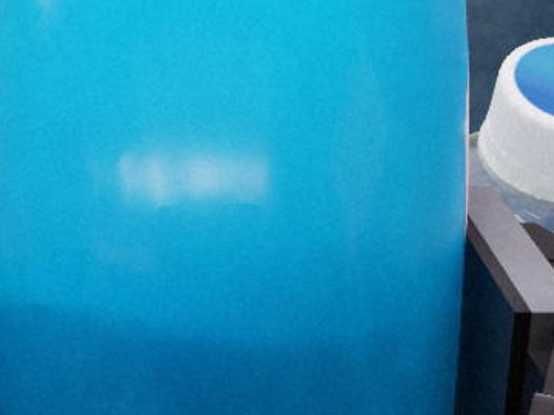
Operator: Camera distance of the spot at 428,65?
1. 51.6 cm
2. 24.7 cm
3. 11.8 cm
4. 107.6 cm
Robot: 3
Operator: Which is nearer in depth, the spot at 233,121 or the spot at 542,53?
1. the spot at 233,121
2. the spot at 542,53
Robot: 1
Operator: Please report the distance between the lens and the spot at 435,259.
1. 20.4 cm
2. 12.2 cm
Robot: 2
